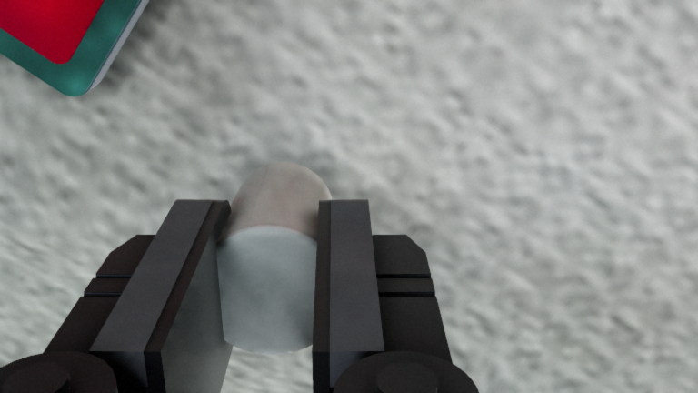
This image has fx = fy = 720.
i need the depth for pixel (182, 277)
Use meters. 0.077 meters.
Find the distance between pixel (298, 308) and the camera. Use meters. 0.094 meters.
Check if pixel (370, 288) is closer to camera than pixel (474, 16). Yes.
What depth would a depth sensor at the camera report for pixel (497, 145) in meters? 0.125 meters.
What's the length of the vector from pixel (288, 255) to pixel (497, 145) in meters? 0.051 meters.
